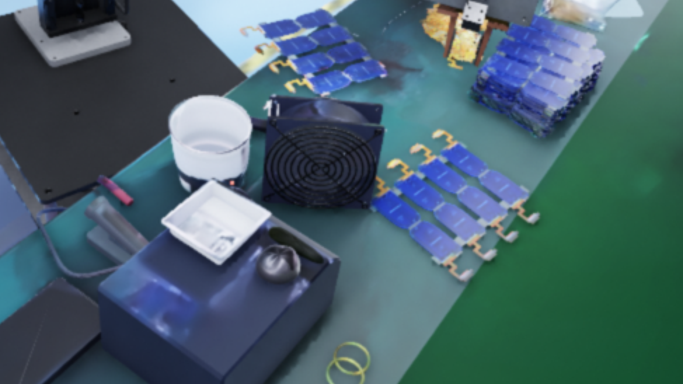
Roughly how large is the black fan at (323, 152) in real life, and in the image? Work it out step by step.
True size ≈ 12.2 cm
Opposite edges: (265, 150), (379, 154)
Size in pixels = √((379 − 265)² + (154 − 150)²) = 114 px
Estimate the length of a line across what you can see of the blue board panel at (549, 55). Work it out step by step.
True size ≈ 10.8 cm
Opposite edges: (505, 37), (581, 68)
Size in pixels = √((581 − 505)² + (68 − 37)²) = 82 px
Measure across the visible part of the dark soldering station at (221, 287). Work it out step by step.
True size ≈ 17.8 cm
Opposite edges: (143, 379), (279, 220)
Size in pixels = √((279 − 143)² + (379 − 220)²) = 209 px
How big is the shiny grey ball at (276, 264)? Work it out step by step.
True size ≈ 3.8 cm
Opposite edges: (255, 264), (299, 264)
Size in pixels = 299 − 255 = 44 px
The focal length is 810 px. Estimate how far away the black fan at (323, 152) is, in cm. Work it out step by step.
Distance = focal length × true size ÷ size in pixels = 810 × 12.2 ÷ 114 = 86.7 cm
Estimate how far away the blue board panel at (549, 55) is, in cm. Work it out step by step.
Distance = focal length × true size ÷ size in pixels = 810 × 10.8 ÷ 82 = 106.7 cm
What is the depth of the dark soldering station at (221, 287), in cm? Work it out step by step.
Distance = focal length × true size ÷ size in pixels = 810 × 17.8 ÷ 209 = 69.0 cm
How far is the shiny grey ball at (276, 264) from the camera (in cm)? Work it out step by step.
Distance = focal length × true size ÷ size in pixels = 810 × 3.8 ÷ 44 = 70.0 cm
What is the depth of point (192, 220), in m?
0.73
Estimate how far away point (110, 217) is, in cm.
78.6
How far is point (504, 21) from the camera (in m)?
1.04
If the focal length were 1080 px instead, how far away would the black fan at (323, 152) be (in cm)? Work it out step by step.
Distance = focal length × true size ÷ size in pixels = 1080 × 12.2 ÷ 114 = 115.6 cm
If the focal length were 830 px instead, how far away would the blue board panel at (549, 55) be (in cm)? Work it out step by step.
Distance = focal length × true size ÷ size in pixels = 830 × 10.8 ÷ 82 = 109.3 cm
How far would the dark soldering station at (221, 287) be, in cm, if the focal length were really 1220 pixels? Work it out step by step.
Distance = focal length × true size ÷ size in pixels = 1220 × 17.8 ÷ 209 = 103.9 cm
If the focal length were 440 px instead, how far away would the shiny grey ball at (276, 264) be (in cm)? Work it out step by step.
Distance = focal length × true size ÷ size in pixels = 440 × 3.8 ÷ 44 = 38.0 cm
